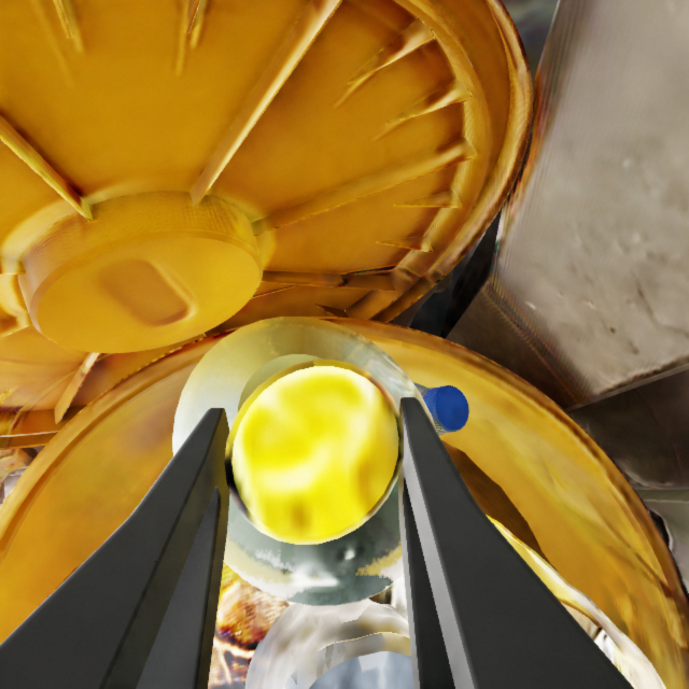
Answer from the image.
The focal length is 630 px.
which is nearer, the surface at (367,676) or the surface at (488,443)
Answer: The surface at (367,676)
In terms of depth, which comes first from the camera: the surface at (619,650) or the surface at (214,507)?
Answer: The surface at (214,507)
Is it the case that the surface at (382,361) lies farther from the camera than the surface at (186,208)? Yes or no?
Answer: No
How far is the surface at (365,95) located from the surface at (488,443)?
Answer: About 319 mm
